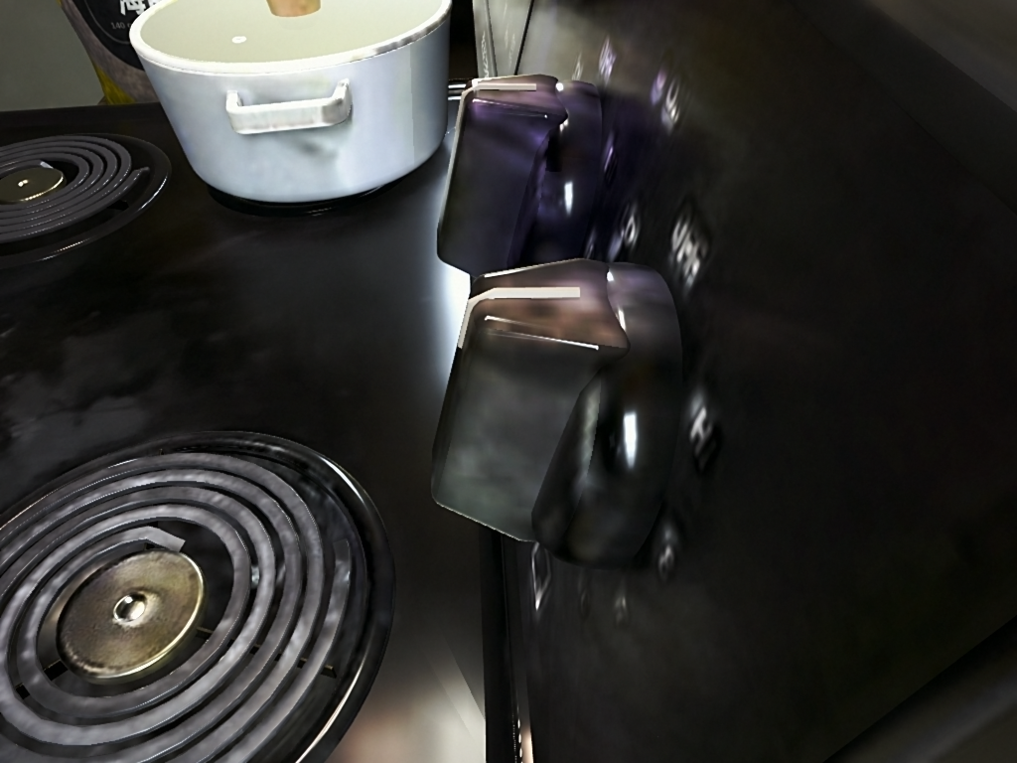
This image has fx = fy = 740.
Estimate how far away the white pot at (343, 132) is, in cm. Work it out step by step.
Physical span ≈ 21.1 cm
Opposite edges: (174, 131), (447, 100)
Span in the image = √((447 - 174)² + (131 - 100)²) = 275 px
Depth = focal length · physical span / span in the image = 740 · 21.1 / 275 = 56.8 cm
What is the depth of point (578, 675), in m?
0.129
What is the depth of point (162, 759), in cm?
32.6
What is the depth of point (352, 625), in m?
0.341
